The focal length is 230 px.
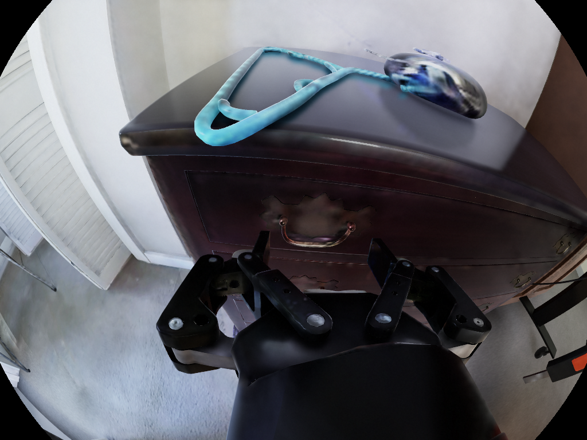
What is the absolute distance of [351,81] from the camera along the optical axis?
0.757 ft

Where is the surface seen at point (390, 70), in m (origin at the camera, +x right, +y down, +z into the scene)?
(0.134, -0.208, 0.244)

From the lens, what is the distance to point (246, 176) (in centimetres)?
16.6

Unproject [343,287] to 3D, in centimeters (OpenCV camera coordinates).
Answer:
(7.3, 9.8, 31.1)

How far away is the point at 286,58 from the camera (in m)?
0.307

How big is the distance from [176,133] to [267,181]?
0.251 feet

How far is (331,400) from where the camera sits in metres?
0.030

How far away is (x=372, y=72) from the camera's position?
260 mm

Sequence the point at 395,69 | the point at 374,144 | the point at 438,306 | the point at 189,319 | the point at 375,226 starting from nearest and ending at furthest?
the point at 189,319, the point at 438,306, the point at 374,144, the point at 375,226, the point at 395,69

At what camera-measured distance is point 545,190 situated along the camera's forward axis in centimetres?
13.8

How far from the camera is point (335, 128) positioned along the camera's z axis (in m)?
0.135

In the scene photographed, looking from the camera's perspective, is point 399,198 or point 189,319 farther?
point 399,198

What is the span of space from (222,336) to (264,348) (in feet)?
0.067

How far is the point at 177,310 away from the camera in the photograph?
74mm

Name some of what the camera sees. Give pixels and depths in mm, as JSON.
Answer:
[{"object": "dresser drawer", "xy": [276, 203], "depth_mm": 185}, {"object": "blue clothes hanger", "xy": [228, 134], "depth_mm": 106}]

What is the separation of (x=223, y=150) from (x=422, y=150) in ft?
0.447

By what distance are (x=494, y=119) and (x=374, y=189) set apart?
40.6 centimetres

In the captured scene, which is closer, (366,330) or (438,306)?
(366,330)
